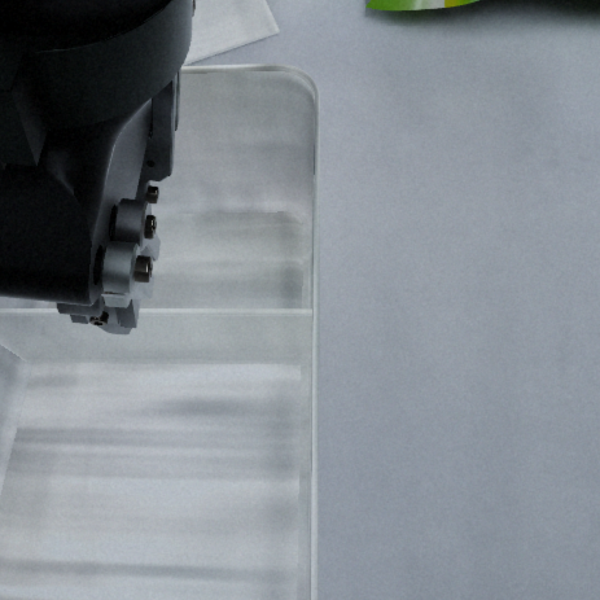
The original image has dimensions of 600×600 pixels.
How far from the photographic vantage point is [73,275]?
0.112 meters

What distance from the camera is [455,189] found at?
1.037 ft

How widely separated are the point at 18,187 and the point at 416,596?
205 mm

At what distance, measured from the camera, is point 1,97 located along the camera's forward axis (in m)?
0.084

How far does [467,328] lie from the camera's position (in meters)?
0.284

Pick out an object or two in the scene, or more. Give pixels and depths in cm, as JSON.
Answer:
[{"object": "plastic divider", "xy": [187, 338], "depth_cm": 25.3}]

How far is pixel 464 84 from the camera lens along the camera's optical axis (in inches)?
13.65

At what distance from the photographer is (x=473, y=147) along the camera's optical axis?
32.7cm

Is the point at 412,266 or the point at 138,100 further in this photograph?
the point at 412,266

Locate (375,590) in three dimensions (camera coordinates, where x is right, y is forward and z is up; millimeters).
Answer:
(27, 242, -105)

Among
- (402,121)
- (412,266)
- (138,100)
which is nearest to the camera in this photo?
(138,100)

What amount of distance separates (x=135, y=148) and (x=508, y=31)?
0.300m

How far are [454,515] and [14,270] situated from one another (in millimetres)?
198

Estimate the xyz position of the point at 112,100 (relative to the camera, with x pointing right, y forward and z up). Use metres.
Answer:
(-0.031, 0.101, 0.033)

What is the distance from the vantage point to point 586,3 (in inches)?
14.55

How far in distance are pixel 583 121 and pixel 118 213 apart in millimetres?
290

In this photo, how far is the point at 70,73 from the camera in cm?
9.1
